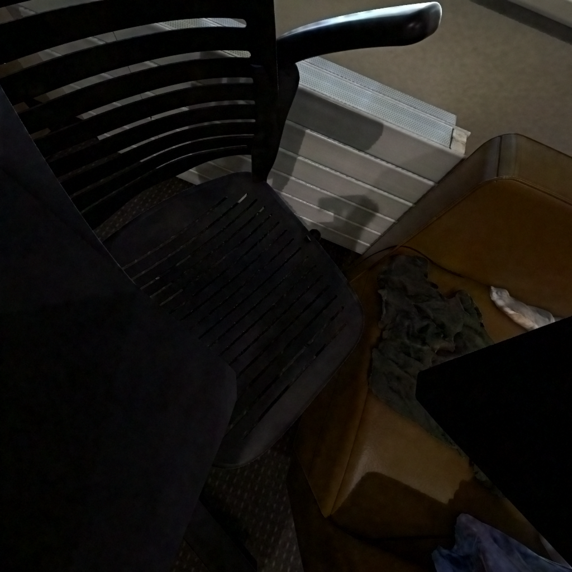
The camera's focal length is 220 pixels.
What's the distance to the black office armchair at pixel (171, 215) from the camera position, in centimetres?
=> Looks like 46 centimetres.
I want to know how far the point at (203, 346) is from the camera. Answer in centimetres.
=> I'd say 6 centimetres.
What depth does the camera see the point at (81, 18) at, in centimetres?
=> It's 22 centimetres away.
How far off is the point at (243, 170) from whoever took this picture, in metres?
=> Looks like 0.68 metres.
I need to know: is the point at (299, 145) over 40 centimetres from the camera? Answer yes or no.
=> yes
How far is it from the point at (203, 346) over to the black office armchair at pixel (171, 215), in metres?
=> ~0.49 metres
